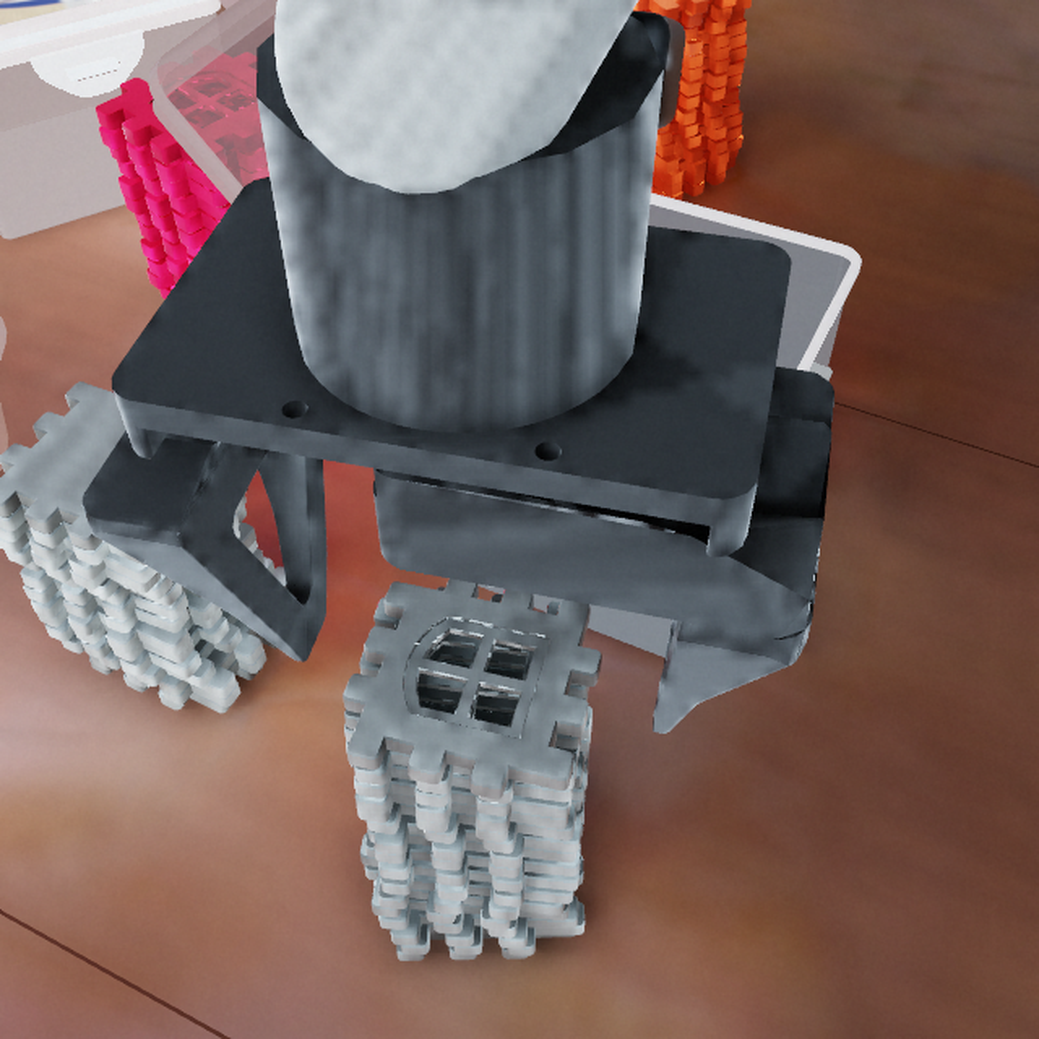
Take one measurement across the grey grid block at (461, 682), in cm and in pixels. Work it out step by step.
Physical span ~ 5.4 cm
Opposite edges: (366, 660), (587, 713)
Apparent span = sqrt((587 - 366)**2 + (713 - 660)**2) = 227 px
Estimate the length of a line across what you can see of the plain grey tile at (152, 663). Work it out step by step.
Physical span ~ 2.3 cm
Opposite edges: (120, 663), (200, 663)
Apparent span = 200 - 120 = 80 px
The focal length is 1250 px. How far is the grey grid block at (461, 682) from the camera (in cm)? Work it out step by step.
Depth = focal length * physical span / apparent span = 1250 * 5.4 / 227 = 29.7 cm
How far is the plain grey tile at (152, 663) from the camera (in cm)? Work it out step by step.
Depth = focal length * physical span / apparent span = 1250 * 2.3 / 80 = 35.9 cm
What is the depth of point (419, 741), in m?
0.27
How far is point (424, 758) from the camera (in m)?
0.27
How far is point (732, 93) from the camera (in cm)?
55.8
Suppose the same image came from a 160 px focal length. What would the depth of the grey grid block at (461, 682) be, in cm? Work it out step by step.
Depth = focal length * physical span / apparent span = 160 * 5.4 / 227 = 3.8 cm
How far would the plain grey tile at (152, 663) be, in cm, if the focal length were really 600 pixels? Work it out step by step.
Depth = focal length * physical span / apparent span = 600 * 2.3 / 80 = 17.2 cm
